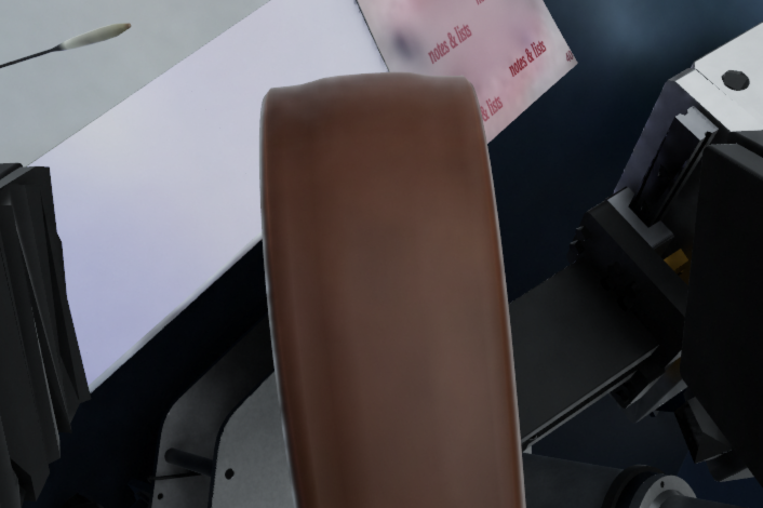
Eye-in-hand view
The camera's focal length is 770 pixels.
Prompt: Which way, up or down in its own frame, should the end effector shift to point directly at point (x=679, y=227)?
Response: Down

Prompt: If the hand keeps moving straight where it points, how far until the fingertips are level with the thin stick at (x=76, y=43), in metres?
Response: 0.159 metres

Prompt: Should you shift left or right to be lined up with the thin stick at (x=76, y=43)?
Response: Left

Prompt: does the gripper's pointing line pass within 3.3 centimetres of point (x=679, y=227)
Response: No

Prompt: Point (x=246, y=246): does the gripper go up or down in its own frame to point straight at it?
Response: Down

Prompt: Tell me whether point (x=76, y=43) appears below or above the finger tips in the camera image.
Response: Above

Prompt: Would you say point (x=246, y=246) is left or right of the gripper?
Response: Left

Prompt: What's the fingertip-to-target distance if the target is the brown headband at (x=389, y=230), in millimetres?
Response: 9 millimetres

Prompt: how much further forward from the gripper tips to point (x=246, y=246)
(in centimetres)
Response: 35.8 centimetres

